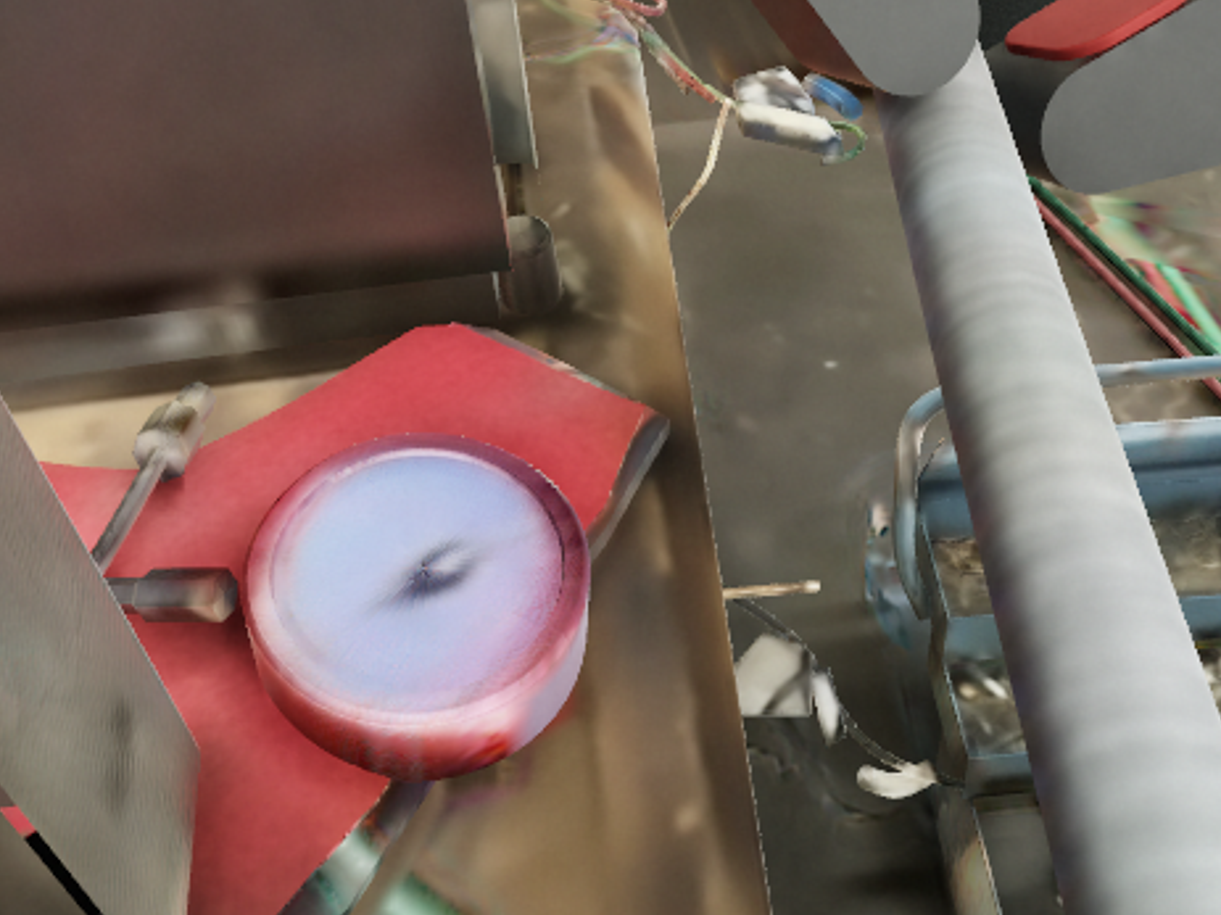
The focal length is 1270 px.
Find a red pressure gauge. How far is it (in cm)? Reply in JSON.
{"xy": [365, 631], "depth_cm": 25.8}
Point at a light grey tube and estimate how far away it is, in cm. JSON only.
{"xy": [1137, 826], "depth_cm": 13.8}
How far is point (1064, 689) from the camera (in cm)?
15.2
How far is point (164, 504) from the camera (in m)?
0.31
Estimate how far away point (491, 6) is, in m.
0.40
